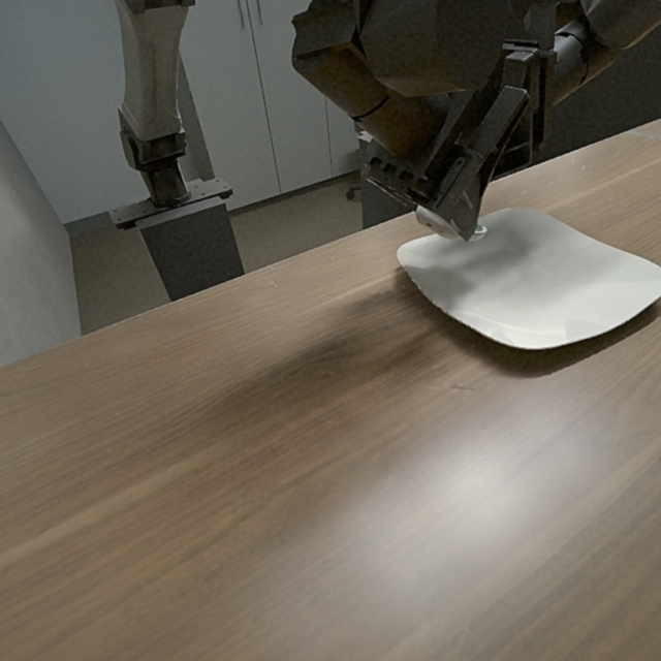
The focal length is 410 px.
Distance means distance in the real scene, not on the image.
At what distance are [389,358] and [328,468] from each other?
12.0 cm

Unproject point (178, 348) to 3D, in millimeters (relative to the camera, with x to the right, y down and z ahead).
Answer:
(-153, 18, 408)

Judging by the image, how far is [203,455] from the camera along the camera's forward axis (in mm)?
313

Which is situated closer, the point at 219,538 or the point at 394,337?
the point at 219,538

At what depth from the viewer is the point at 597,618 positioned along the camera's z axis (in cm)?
21.7

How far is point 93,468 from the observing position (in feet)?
1.029

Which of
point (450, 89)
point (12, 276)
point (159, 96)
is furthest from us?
point (12, 276)

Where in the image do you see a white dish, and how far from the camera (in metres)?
(541, 273), 0.435 metres

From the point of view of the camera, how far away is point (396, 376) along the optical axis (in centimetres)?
35.5

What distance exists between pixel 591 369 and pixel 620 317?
6.0 cm

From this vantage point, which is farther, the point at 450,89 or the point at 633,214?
the point at 633,214

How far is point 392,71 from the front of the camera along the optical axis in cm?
21.2

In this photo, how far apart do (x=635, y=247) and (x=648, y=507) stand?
331mm

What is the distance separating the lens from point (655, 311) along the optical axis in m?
0.386

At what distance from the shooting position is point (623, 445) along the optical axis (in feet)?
0.945

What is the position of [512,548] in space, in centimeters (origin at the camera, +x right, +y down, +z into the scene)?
(11.0, 13.2, 24.5)

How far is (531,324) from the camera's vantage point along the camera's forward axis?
0.369 m

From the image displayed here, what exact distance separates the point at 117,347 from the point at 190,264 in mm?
309
